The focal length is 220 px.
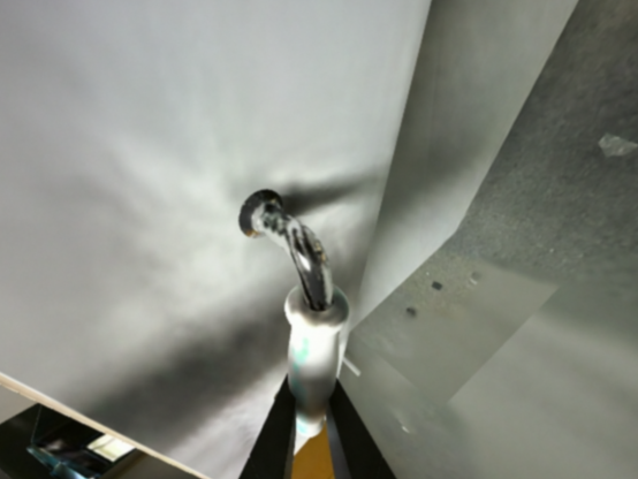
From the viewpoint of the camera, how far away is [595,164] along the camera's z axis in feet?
1.857

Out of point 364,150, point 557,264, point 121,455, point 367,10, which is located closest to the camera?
point 367,10

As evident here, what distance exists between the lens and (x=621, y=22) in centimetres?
48.1

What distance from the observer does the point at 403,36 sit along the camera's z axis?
0.071 metres

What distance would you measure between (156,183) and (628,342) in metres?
1.047

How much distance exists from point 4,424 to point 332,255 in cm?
80.4

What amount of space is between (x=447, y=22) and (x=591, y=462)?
1373 mm

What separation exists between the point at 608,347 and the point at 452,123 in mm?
837

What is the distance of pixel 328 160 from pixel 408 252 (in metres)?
0.410

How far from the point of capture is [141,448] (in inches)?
5.24

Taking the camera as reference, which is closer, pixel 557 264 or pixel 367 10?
pixel 367 10

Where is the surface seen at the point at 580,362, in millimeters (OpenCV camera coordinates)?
(760, 366, 732)

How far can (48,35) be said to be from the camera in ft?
0.082

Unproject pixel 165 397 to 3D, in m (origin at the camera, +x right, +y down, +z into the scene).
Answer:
(-0.051, 0.052, 0.067)

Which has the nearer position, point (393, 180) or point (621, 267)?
point (393, 180)

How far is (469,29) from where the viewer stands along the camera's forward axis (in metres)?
0.222

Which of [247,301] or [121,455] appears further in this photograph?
[121,455]

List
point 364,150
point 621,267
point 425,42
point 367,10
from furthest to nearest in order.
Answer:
1. point 621,267
2. point 425,42
3. point 364,150
4. point 367,10

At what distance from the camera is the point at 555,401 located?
82.6 centimetres

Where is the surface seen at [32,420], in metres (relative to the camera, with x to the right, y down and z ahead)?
(-0.620, 0.392, 0.411)

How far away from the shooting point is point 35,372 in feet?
0.125

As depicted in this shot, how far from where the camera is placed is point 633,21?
47.3cm
